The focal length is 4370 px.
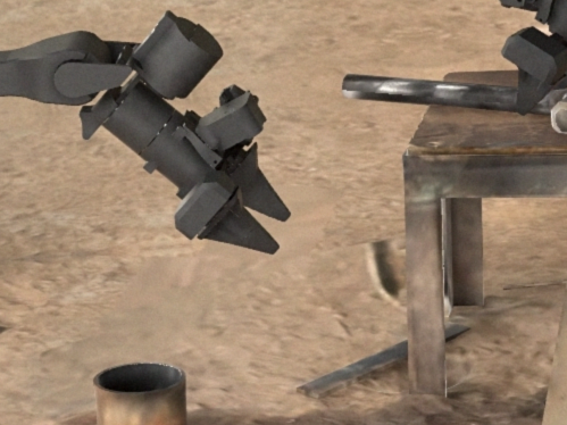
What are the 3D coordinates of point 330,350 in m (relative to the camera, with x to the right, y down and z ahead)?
(0.050, 0.147, 4.650)

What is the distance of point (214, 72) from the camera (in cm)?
558.4

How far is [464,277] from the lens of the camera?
472.8 cm

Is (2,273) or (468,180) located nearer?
(468,180)

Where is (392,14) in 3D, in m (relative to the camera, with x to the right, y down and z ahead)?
(0.144, -0.263, 5.784)

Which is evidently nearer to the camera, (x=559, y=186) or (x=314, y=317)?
(x=559, y=186)

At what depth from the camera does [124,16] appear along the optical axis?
584.1cm

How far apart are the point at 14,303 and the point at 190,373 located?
0.30 metres

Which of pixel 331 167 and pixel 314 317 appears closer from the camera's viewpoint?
pixel 314 317

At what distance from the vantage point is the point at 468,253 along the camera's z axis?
4718mm

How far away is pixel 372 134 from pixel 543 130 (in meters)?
0.88

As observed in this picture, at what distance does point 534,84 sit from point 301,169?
2.667 feet

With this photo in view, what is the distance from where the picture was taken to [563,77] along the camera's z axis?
4.40m

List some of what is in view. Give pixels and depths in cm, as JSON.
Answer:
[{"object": "stool", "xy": [441, 246], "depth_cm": 444.7}, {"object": "flat steel bar", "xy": [333, 383], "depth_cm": 454.0}, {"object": "hammer", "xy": [389, 93], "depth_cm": 456.9}]

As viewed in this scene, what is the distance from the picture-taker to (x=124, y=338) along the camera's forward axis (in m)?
4.71

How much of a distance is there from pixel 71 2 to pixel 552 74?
1652 millimetres

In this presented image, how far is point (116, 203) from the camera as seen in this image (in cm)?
511.8

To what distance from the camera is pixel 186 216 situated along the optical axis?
4098 mm
